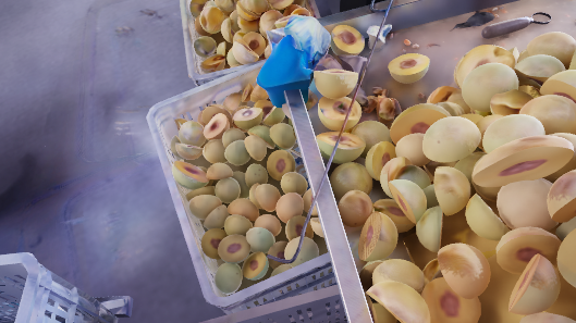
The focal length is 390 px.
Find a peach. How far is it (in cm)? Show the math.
Location: (404, 72)
Edge pixels: (390, 73), (428, 63)
Size in the image = √((428 - 390)² + (73 - 63)²) = 39 px
Actual size ≈ 6.4 cm
Depth = focal length × actual size / size in the image = 390 × 6.4 / 39 = 64.0 cm
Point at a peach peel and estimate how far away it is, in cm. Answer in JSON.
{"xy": [388, 113], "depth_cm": 64.1}
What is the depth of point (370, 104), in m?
0.669
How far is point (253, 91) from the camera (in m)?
0.914
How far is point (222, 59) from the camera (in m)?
1.048
